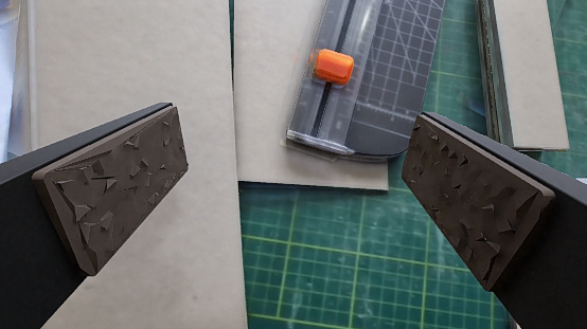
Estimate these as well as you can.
Verify: TCP axis passes within 2 inches of the surface at [197, 220]. Answer yes or no.
Answer:
no
In which direction and by how much should the end effector translate sideways to align with the surface at [545, 50]?
Answer:
right 7.2 inches
tell me up or down in the wrist image to point at the surface at [545, 50]
Answer:
up
please estimate depth for the surface at [197, 220]
Answer:
5.9 inches
